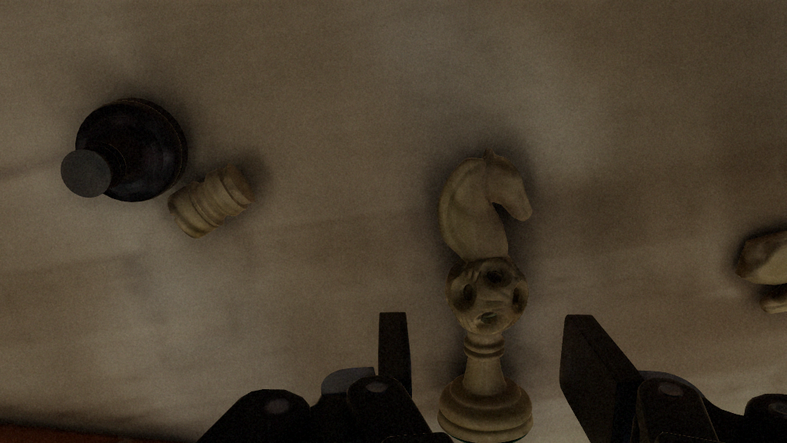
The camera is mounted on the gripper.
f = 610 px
1. the broken black chessman less than 20 centimeters from the end effector fingertips
Return JSON.
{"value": true}
2. What translation, sideways and vertical only, points the jaws at the spot at (627, 41) in centimeters? Return JSON. Positive means right and up.
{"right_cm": 5, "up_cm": 8}
3. How far away from the fingertips is the spot at (334, 312) in centimeters? Return JSON.
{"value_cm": 6}
4. what correction lines the end effector up with the spot at (626, 111)? horizontal and vertical
I need it in centimeters. Return JSON. Use signs: + is right and up.
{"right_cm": 5, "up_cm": 6}
